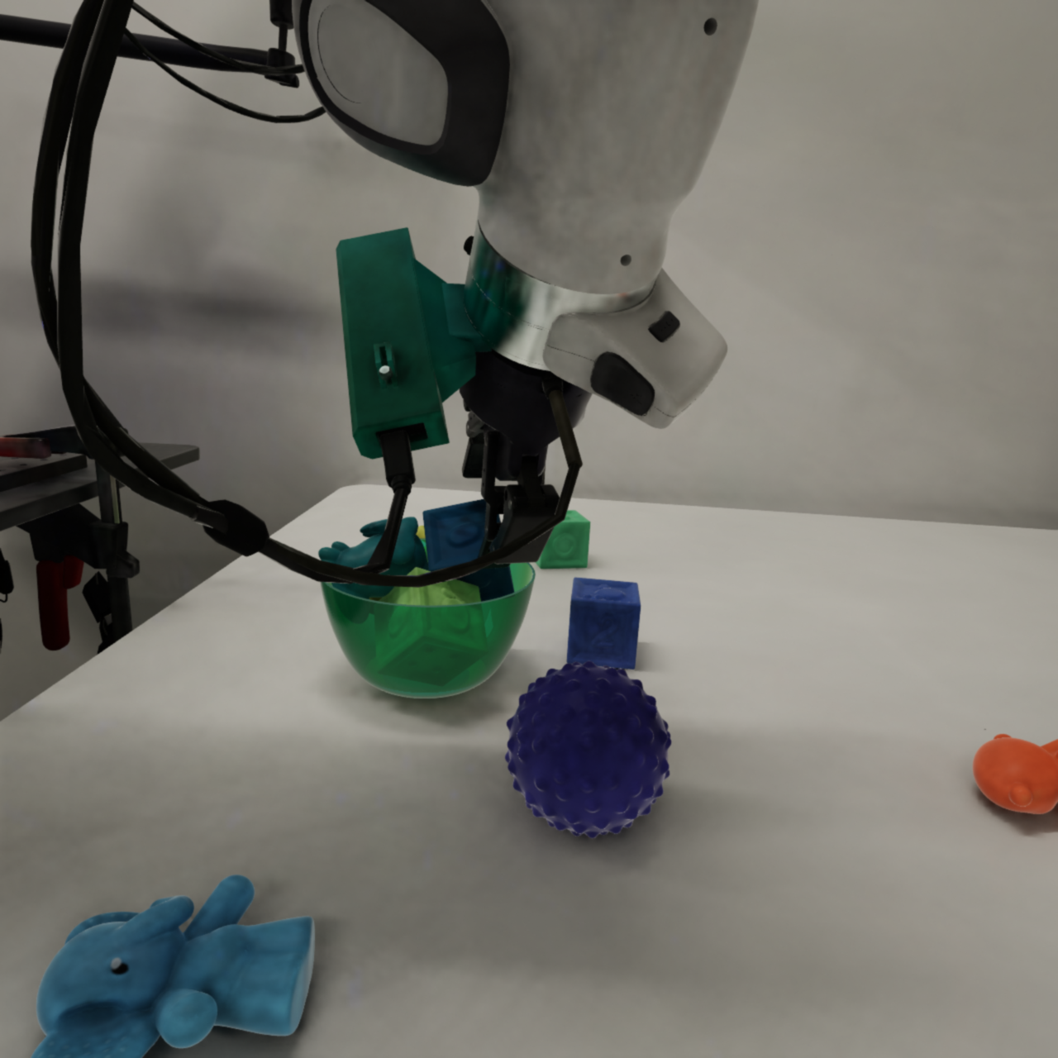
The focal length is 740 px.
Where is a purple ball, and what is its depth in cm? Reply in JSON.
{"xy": [602, 779], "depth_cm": 34.3}
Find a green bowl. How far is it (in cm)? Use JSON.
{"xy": [469, 655], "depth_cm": 47.5}
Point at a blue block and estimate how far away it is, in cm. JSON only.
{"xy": [596, 606], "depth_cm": 56.4}
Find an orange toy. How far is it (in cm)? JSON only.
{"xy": [1011, 770], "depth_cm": 41.0}
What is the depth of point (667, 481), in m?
1.17
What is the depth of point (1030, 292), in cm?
106.8
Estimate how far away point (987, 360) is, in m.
1.09
